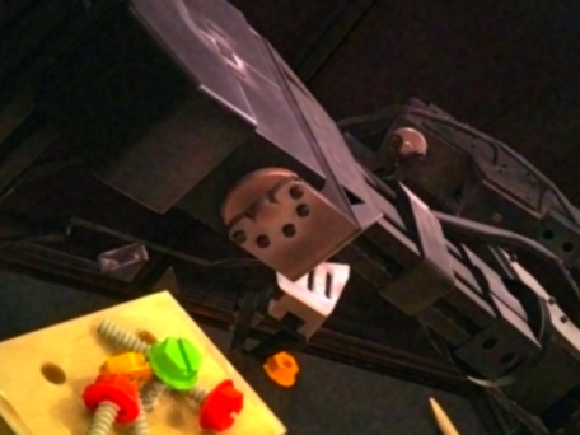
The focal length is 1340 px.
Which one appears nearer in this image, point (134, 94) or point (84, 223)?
point (134, 94)

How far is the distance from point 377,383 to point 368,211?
0.84 m

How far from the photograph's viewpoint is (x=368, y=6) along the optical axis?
970 mm

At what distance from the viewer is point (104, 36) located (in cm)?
35.9

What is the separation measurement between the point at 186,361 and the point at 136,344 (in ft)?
0.15

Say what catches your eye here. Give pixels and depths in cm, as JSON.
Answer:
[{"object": "green screw", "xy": [174, 355], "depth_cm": 77.7}, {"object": "red slotted fastener", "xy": [233, 402], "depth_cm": 81.0}, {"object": "red screw", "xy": [107, 400], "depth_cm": 75.5}]

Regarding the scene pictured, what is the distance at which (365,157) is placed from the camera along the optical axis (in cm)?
93.9

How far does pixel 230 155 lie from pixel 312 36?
62.7 centimetres

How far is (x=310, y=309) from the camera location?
0.92 meters

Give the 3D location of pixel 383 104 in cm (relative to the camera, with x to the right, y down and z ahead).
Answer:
(7.5, -9.0, 107.0)

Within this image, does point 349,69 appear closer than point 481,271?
No

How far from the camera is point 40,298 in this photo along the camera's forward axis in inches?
40.82

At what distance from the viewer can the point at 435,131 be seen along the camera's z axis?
0.90 metres

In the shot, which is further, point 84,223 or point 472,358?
point 472,358

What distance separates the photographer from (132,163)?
368mm

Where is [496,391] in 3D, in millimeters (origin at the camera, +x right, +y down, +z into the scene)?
(88, 74, 573)

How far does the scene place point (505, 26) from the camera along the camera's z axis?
105.1 centimetres

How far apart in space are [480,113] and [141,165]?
77.1cm
